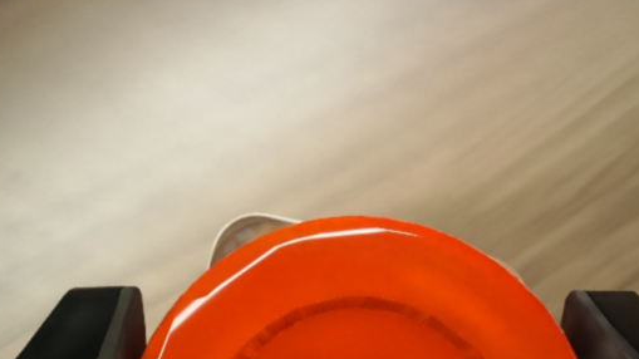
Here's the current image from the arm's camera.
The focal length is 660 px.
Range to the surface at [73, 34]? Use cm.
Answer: 20.0 cm
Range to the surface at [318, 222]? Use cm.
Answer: 6.1 cm
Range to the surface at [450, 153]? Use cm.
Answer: 20.0 cm
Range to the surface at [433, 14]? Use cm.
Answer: 20.5 cm
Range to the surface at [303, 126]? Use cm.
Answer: 19.9 cm
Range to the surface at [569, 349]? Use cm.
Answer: 6.0 cm
